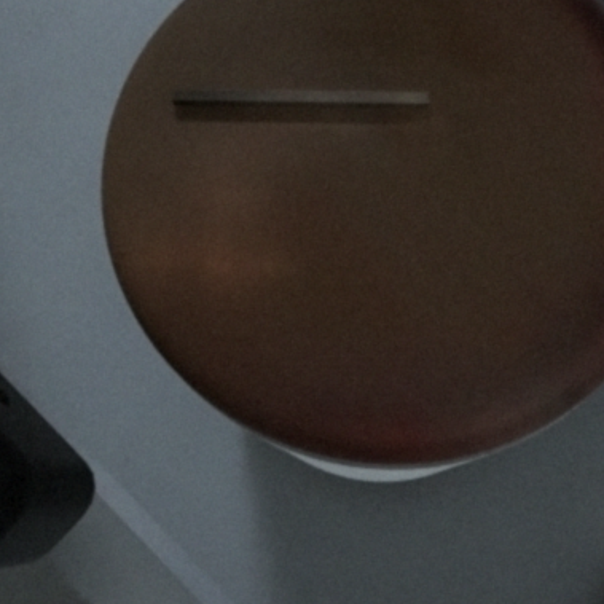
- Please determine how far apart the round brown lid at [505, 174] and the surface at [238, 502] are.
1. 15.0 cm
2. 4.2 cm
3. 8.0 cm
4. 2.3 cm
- 1. 15.0 cm
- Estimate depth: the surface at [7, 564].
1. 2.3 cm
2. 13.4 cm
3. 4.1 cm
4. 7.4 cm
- 2. 13.4 cm
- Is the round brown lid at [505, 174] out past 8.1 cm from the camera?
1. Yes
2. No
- 1. Yes
